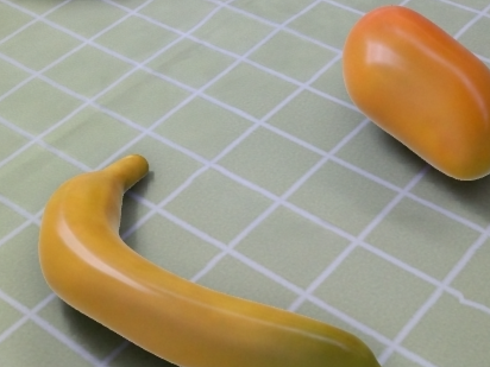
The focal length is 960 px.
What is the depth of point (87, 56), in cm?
58.0
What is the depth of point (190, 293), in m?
0.385
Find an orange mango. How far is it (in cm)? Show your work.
Position in the image: (410, 99)
Edges: (395, 137), (464, 46)
Size in the image = √((464 - 395)² + (137 - 46)²) = 114 px
Real size ≈ 5.7 cm
Depth = focal length · real size / size in the image = 960 · 5.7 / 114 = 48.0 cm
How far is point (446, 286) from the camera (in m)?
0.425
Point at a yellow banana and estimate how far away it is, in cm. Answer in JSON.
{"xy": [184, 335], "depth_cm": 37.7}
